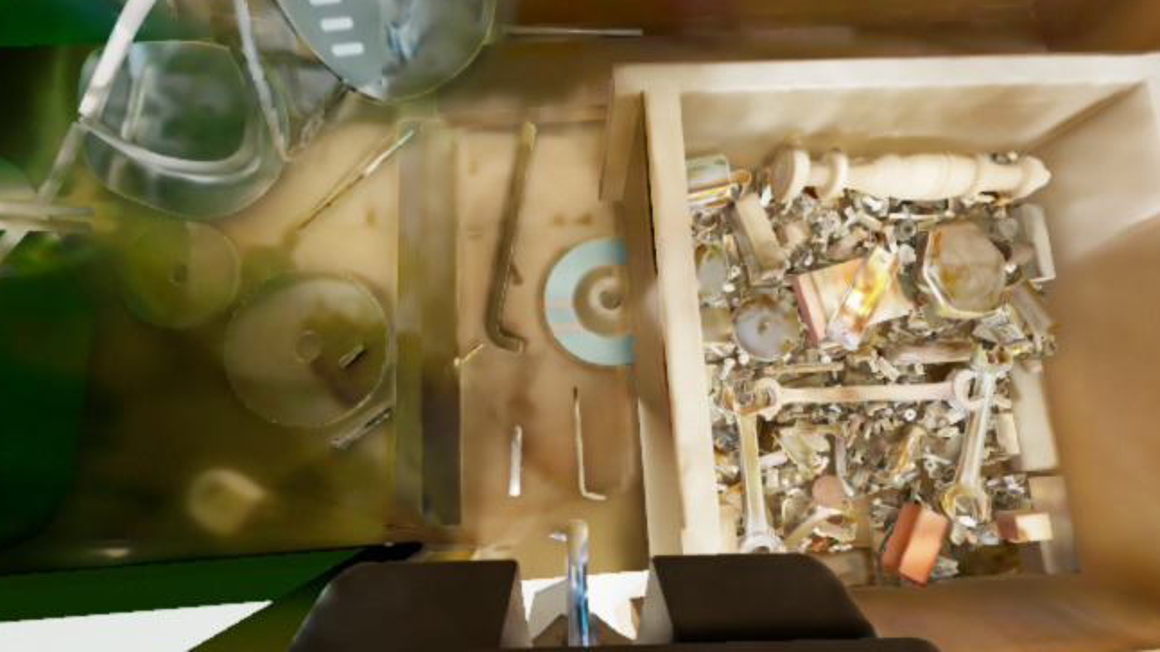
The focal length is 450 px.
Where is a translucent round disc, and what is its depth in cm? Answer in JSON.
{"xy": [260, 317], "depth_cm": 33.1}
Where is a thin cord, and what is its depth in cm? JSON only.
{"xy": [251, 51], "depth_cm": 23.9}
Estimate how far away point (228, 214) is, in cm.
33.7
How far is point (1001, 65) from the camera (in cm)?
24.6
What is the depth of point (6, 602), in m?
0.294
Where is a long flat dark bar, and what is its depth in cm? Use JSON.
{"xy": [440, 434], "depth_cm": 32.7}
